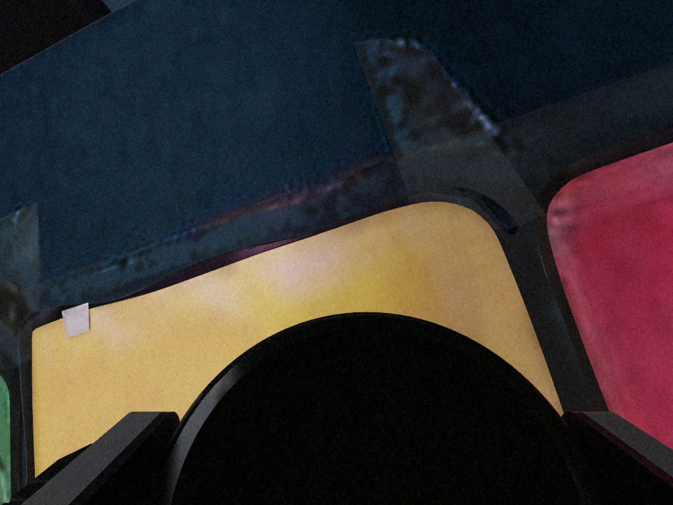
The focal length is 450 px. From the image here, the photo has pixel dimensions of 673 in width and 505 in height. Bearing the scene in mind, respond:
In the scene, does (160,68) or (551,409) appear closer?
(551,409)

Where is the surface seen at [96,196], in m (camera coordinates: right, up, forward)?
(-0.150, 0.035, 0.281)

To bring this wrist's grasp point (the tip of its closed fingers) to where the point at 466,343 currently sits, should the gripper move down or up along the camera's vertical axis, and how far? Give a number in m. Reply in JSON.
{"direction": "up", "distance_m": 0.020}

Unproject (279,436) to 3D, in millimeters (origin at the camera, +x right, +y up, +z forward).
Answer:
(-9, -28, 68)

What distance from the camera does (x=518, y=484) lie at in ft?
0.21

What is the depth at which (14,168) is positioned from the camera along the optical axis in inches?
12.25

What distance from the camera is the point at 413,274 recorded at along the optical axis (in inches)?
8.04

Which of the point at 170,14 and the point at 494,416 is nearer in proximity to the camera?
the point at 494,416

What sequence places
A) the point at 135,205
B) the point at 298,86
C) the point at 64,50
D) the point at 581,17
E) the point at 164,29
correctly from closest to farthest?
the point at 581,17
the point at 298,86
the point at 135,205
the point at 164,29
the point at 64,50

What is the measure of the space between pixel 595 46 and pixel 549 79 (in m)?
0.02

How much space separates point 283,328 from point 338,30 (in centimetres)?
16.3

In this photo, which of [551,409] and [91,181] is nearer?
[551,409]

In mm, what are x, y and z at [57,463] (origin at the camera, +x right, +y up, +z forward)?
(-39, -30, 63)

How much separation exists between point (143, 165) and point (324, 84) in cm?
12.1

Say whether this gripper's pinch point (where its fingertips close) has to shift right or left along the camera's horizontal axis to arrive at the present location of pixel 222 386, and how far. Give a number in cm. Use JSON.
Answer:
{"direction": "left", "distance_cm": 2.4}

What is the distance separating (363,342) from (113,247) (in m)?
0.24

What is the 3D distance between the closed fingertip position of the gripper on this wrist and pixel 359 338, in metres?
0.02

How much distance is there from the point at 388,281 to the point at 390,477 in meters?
0.14

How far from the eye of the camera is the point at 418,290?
20.2 cm

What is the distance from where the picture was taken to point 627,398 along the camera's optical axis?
0.17 m

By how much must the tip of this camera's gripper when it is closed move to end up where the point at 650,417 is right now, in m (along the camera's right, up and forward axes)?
(0.111, -0.025, 0.092)

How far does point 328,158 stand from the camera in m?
0.23

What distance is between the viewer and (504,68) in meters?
0.21

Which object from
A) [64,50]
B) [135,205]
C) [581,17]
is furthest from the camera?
[64,50]

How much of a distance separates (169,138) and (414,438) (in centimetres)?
25.2

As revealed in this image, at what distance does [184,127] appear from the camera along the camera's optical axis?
26.9 centimetres

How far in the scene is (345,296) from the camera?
213 mm
